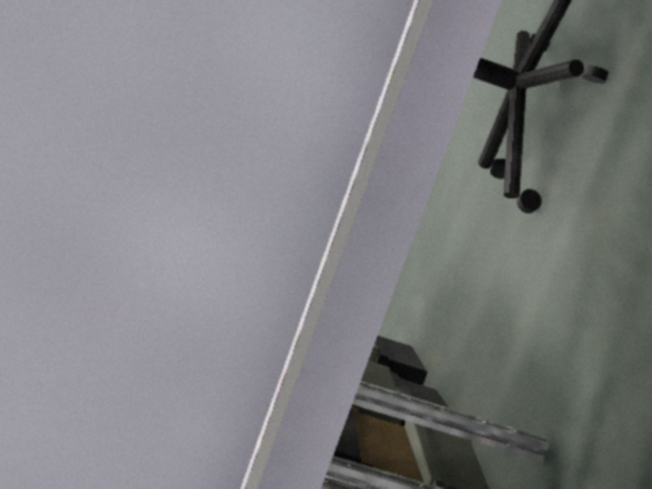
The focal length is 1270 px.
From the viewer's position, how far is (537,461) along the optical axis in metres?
2.62

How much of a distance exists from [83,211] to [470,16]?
366mm

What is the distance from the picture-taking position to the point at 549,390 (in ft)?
8.79

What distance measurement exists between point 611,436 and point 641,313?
0.23 meters

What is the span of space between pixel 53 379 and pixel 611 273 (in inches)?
64.62

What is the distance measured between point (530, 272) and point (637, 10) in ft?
2.14

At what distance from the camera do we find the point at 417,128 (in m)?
1.08

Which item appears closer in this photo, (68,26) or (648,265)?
(68,26)

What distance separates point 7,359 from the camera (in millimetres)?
1110

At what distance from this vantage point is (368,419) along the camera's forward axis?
3.07 metres

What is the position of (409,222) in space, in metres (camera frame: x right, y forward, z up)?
(0.072, 1.105, 0.019)

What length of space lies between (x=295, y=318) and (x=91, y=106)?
0.26 meters

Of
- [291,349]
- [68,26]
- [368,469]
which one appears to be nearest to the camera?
[68,26]

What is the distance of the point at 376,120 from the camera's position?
106.1 cm

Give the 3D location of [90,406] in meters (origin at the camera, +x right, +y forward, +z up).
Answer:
(-0.210, 1.126, -0.144)

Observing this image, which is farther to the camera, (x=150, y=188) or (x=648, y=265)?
(x=648, y=265)

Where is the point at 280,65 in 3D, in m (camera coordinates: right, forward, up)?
(-0.038, 1.064, 0.149)

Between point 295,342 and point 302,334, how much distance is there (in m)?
0.01

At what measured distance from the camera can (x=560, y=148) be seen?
10.251ft

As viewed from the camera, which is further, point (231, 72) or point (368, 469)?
point (368, 469)

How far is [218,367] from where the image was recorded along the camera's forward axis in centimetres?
112.6

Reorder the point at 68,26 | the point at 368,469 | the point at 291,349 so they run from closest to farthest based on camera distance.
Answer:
the point at 68,26 → the point at 291,349 → the point at 368,469

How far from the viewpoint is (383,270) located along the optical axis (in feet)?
3.66
